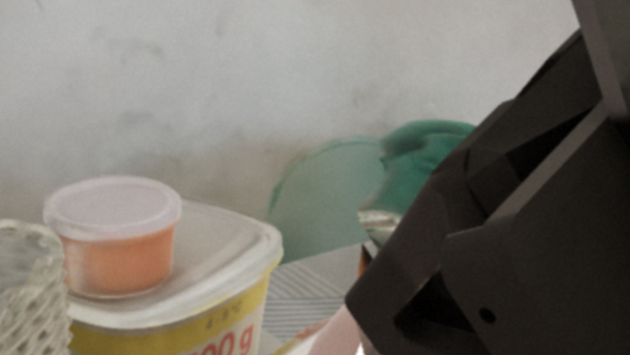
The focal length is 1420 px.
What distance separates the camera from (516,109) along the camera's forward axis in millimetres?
210

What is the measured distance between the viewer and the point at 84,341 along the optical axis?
686mm

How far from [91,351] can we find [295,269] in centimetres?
25.6

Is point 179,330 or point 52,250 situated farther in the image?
point 179,330

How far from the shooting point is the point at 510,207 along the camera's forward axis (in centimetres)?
17.3

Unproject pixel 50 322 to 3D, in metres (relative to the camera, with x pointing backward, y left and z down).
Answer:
(-0.586, 0.109, 0.059)

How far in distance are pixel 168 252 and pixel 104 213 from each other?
3.7 centimetres

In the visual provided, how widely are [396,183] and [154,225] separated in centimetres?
21.9

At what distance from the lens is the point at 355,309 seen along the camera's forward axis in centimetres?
27.5

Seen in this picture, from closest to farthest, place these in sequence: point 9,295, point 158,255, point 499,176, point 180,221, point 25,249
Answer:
point 499,176, point 9,295, point 25,249, point 158,255, point 180,221

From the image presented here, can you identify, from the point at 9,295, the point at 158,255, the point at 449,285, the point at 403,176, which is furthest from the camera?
the point at 403,176

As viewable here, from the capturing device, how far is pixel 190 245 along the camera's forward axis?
2.427ft

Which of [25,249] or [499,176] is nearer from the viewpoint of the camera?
[499,176]

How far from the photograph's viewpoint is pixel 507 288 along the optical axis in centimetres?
17.0

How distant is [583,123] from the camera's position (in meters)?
0.186

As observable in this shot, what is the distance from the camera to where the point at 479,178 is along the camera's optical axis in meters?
0.201

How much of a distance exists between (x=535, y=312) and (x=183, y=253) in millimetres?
569

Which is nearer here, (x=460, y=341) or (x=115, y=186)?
(x=460, y=341)

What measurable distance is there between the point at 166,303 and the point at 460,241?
0.508 m

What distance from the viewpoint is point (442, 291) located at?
27.4cm

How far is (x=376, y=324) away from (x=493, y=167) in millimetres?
80

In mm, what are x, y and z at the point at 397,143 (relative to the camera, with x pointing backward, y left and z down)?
(-875, -51, -21)

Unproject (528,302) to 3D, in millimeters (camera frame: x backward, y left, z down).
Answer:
(-169, -26, 15)
